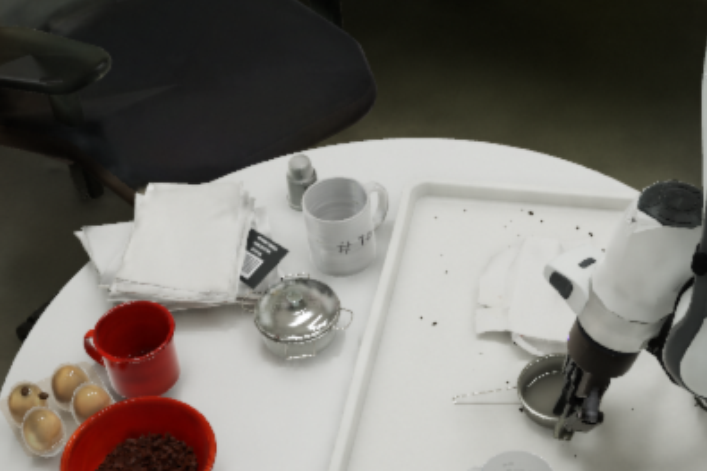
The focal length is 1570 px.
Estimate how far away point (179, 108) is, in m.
2.489
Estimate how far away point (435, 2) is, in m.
3.512
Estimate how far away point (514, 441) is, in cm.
173.9
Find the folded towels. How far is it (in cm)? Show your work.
Location: (197, 226)
Endpoints: (134, 226), (237, 239)
Size in pixels = sqrt((237 - 134)**2 + (239 - 226)**2) = 104 px
Actual size ~ 12.7 cm
Distance from the camera = focal length * actual size / size in pixels = 1570 * 12.7 / 104 = 191.7 cm
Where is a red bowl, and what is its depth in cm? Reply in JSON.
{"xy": [92, 434], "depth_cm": 170.8}
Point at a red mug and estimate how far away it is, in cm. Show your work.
Location: (129, 353)
Endpoints: (111, 310), (170, 388)
Size in pixels = sqrt((170 - 111)**2 + (388 - 310)**2) = 98 px
Actual size ~ 11.2 cm
Distance from the camera = focal length * actual size / size in pixels = 1570 * 11.2 / 98 = 179.4 cm
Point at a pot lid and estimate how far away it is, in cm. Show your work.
Location: (285, 314)
Endpoints: (256, 316), (337, 300)
Size in pixels = sqrt((337 - 256)**2 + (316 - 300)**2) = 83 px
Actual size ~ 9.6 cm
Distance from the camera = focal length * actual size / size in pixels = 1570 * 9.6 / 83 = 181.6 cm
